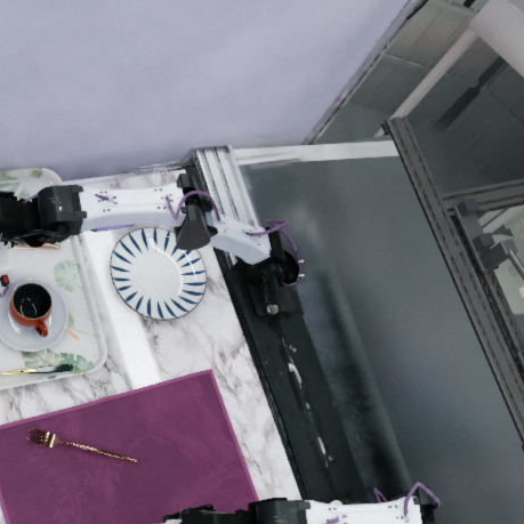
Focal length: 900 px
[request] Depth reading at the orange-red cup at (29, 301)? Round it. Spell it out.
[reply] Six feet
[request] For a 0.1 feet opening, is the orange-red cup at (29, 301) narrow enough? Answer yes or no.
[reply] No
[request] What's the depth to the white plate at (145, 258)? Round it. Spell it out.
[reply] Six feet
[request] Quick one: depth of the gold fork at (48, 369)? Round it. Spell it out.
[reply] Six feet
